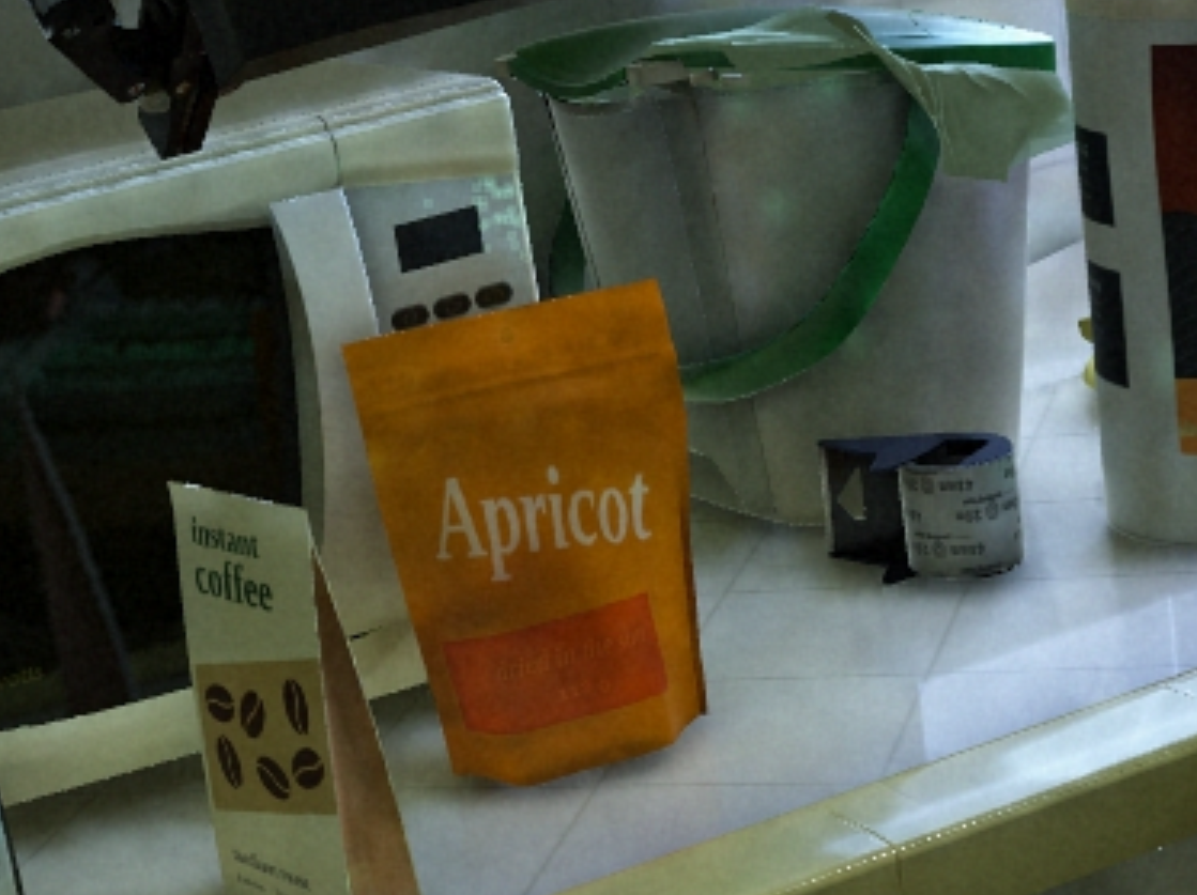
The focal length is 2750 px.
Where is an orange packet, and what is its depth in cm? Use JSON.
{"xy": [505, 431], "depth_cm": 105.6}
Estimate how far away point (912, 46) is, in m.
1.23
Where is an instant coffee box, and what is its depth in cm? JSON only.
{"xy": [280, 758], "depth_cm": 95.9}
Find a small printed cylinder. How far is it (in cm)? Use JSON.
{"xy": [970, 498], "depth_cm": 118.7}
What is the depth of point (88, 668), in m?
1.09
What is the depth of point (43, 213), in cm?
105.1
